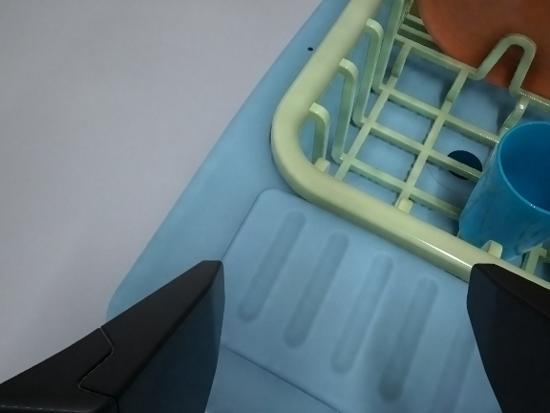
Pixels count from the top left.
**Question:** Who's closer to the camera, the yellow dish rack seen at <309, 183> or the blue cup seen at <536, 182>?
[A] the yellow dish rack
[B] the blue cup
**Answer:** A

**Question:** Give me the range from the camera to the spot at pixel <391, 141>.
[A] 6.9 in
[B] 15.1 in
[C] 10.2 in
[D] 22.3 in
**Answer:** C

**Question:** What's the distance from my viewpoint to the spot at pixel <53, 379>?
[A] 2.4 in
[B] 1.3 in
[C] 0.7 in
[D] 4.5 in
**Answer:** A

